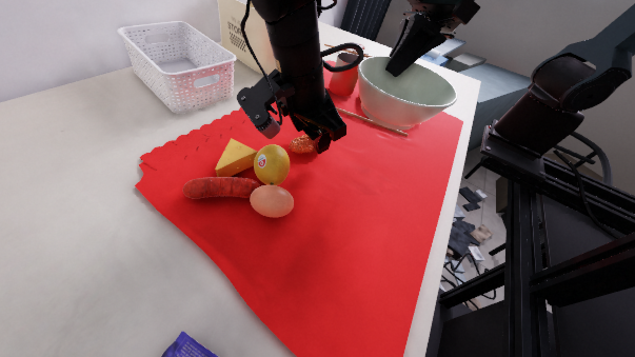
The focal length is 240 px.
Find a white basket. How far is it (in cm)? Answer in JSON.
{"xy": [175, 82], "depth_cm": 41.1}
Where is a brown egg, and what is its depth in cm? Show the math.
Pixel: (278, 196)
Opposite edges: (249, 201), (293, 201)
Size in the image = 293 − 249 = 44 px
Actual size ≈ 5.6 cm
Distance = focal length × actual size / size in the image = 240 × 5.6 / 44 = 30.5 cm
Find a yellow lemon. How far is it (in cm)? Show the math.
Pixel: (273, 174)
Opposite edges: (253, 164), (289, 164)
Size in the image = 289 − 253 = 36 px
Actual size ≈ 5.1 cm
Distance = focal length × actual size / size in the image = 240 × 5.1 / 36 = 34.0 cm
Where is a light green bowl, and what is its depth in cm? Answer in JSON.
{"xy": [413, 105], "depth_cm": 27.3}
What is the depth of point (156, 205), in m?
0.314
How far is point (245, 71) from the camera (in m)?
0.619
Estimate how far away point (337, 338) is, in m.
0.243
